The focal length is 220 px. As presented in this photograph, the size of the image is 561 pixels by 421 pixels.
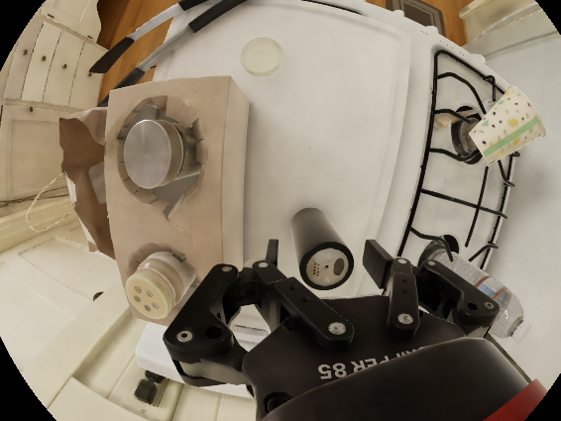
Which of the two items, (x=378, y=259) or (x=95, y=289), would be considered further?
(x=95, y=289)

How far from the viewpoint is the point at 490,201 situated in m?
0.282

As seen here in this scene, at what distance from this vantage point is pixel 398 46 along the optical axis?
174mm

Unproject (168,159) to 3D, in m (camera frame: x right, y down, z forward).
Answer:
(-0.067, -0.029, 0.116)

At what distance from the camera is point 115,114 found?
0.127m

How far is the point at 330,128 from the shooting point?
203mm

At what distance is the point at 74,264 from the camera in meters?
0.592

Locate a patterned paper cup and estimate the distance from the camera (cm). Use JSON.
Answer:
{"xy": [519, 120], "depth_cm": 13.9}

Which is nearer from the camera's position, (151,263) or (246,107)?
(151,263)

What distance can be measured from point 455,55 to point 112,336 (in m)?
0.766

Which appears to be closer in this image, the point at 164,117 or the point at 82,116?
the point at 164,117

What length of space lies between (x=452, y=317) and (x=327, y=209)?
0.166 metres

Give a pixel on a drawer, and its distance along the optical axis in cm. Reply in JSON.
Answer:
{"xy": [65, 97], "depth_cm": 73.2}

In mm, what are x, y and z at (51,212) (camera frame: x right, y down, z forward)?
(-1262, 25, 734)

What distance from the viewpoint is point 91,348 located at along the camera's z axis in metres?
0.221

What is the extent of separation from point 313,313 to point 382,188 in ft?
0.617

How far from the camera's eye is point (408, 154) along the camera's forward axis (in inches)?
9.69

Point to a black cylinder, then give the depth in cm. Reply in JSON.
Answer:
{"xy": [337, 262], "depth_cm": 14.1}

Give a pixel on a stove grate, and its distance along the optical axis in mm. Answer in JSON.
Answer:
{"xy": [428, 143], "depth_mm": 240}

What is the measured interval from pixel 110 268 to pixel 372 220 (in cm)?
90.6

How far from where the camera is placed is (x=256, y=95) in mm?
196
